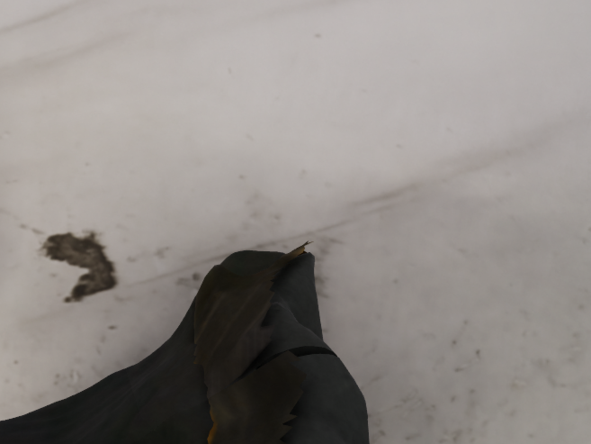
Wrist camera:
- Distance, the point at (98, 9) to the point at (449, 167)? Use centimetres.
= 16.2
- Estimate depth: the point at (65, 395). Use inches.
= 10.5
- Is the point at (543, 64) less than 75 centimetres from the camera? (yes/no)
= yes
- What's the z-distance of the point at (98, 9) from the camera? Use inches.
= 12.5
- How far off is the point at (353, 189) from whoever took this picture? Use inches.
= 11.6
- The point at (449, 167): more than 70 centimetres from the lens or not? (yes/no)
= no
